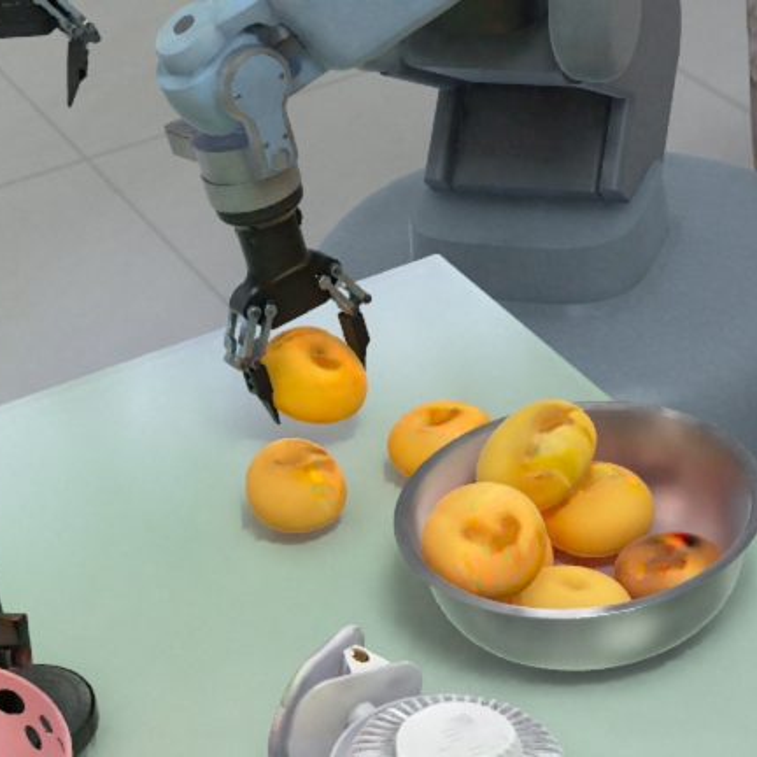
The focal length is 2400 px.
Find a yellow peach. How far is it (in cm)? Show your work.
Pixel: (304, 377)
Opposite edges: (301, 326), (329, 423)
Span in pixels = √((329 - 301)² + (423 - 326)²) = 101 px
Real span ≈ 8.6 cm
Depth = focal length · real span / span in pixels = 2400 · 8.6 / 101 = 204.4 cm
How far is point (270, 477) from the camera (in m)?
1.838
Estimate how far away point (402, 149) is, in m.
3.327
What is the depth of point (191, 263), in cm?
310.2
